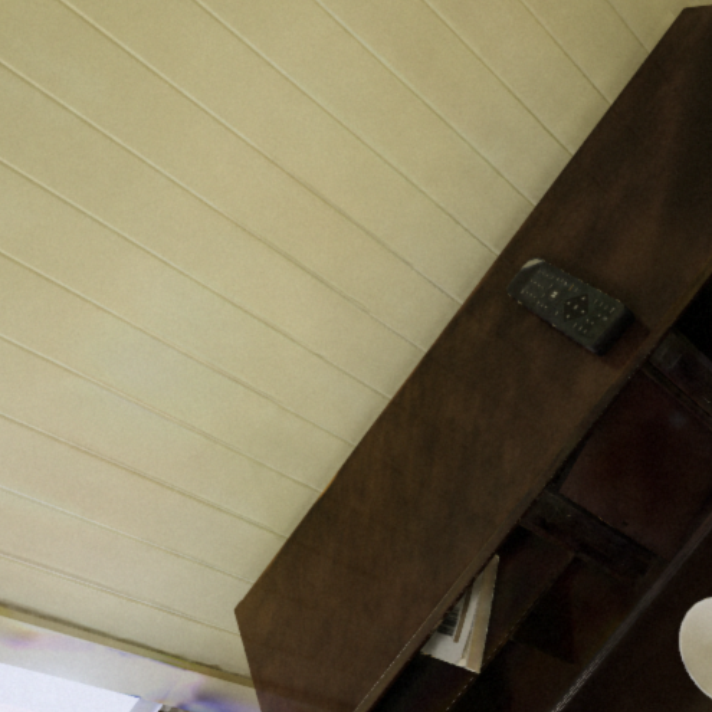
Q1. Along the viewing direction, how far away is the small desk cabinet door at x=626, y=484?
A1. 70.8 cm

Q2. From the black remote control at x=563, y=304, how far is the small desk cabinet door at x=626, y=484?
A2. 20.1 cm

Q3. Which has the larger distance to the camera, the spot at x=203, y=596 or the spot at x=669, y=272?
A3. the spot at x=203, y=596

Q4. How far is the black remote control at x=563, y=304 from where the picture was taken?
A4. 69.5 cm

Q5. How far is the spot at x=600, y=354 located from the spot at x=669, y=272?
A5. 10.6 cm

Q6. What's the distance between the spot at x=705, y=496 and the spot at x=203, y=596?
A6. 65.9 cm

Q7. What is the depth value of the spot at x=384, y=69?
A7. 72.5 cm

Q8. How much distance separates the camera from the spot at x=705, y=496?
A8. 78.0 cm

